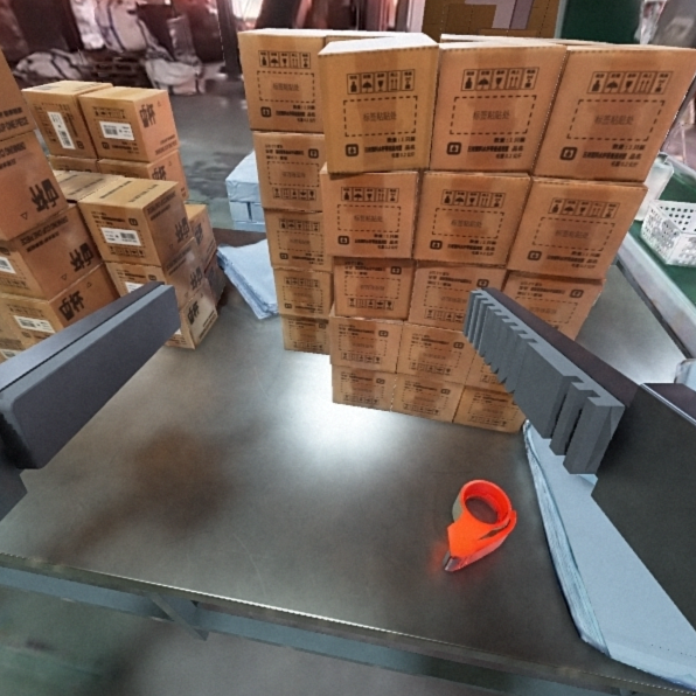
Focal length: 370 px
what is distance of the small brown box at <389, 71> to the camera
Report lengths in cm. No need to be exact. -> Estimated at 41 cm.
what is distance of the spot at <355, 339> to the camera
Report lengths in cm. No need to be exact. -> Estimated at 69 cm.
what is distance of the spot at <181, 362> to the camera
Report lengths in cm. No need to be exact. -> Estimated at 90 cm.
what is distance of the spot at <165, 392> to the camera
Report lengths in cm. No need to be exact. -> Estimated at 82 cm.
what is distance of the spot at <126, 605> to the camera
Report lengths in cm. No need to be exact. -> Estimated at 99 cm.
